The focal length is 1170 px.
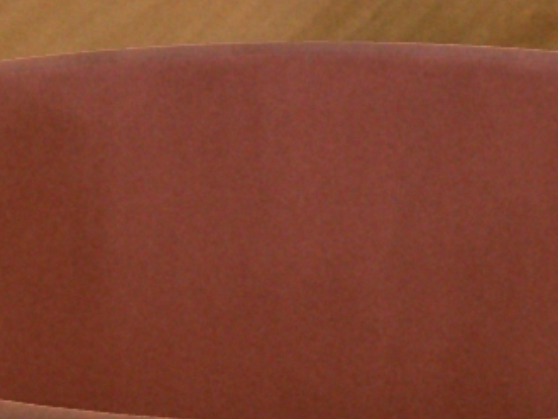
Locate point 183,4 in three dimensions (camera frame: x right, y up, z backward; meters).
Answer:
(-0.020, 0.043, -0.243)

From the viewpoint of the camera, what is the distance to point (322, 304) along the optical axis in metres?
0.11

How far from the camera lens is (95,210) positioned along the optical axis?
0.10m

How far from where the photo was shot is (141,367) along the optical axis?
107 mm

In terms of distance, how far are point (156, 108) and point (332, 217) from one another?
0.02 m

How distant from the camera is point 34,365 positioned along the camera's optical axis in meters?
0.10

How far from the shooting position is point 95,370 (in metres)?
0.10

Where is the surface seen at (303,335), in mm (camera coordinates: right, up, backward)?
(2, -12, -111)

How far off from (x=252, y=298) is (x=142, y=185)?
0.01m

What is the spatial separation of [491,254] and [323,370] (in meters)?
0.02

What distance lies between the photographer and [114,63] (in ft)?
0.33

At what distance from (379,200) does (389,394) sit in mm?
19

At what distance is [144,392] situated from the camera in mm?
108

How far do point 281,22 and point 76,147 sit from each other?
144 millimetres

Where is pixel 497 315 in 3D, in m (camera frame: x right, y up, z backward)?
(0.020, -0.010, -0.106)

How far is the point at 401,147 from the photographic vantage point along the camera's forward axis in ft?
0.35

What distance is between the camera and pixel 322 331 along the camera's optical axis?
0.11m

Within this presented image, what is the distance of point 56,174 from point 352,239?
0.091 ft
